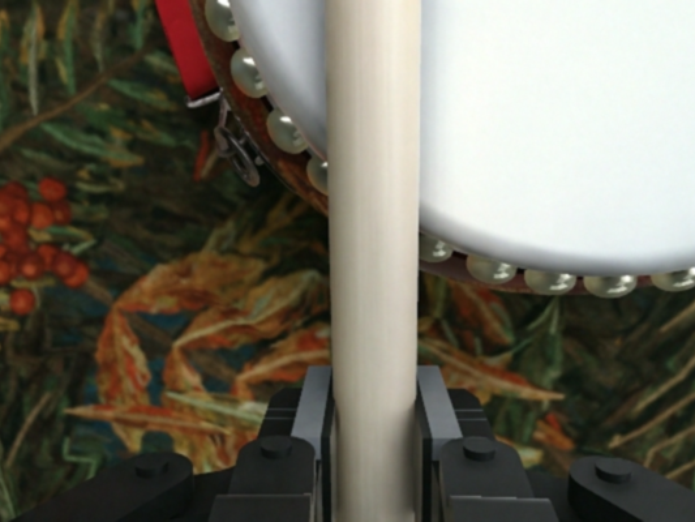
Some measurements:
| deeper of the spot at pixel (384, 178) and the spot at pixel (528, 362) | The spot at pixel (528, 362). |
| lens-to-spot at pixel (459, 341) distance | 26.4 centimetres. |
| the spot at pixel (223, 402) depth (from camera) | 27.0 centimetres. |
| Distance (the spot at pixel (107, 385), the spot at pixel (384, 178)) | 18.8 centimetres. |
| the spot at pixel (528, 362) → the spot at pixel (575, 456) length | 4.2 centimetres. |
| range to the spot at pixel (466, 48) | 13.3 centimetres. |
